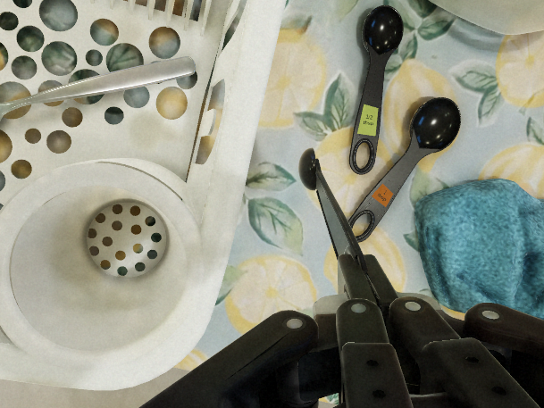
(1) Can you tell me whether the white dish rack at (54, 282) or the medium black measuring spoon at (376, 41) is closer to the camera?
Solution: The white dish rack.
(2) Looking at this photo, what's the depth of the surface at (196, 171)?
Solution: About 30.8 centimeters.
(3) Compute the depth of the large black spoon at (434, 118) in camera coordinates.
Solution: About 38.5 centimeters.
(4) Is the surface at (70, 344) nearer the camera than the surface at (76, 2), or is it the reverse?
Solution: The surface at (70, 344).
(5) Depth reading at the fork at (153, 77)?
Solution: About 33.3 centimeters.
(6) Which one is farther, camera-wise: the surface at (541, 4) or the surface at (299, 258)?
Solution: The surface at (299, 258).
